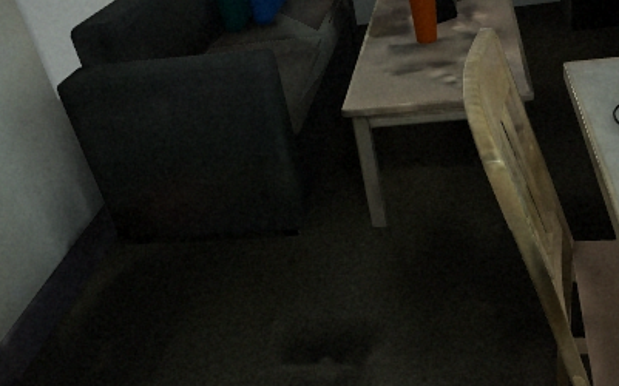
> Work out how far pixel (419, 263) is from the camera's viewpoint.
about 1.96 meters
> Give the depth of the orange cylinder at pixel (420, 27) relative to the camera.
about 2.17 meters
> Can you estimate how far pixel (419, 263) is from the orange cylinder at pixel (420, 27)?
about 0.81 meters
> How far into the scene is pixel (79, 71), counting from the camera?
about 2.07 meters
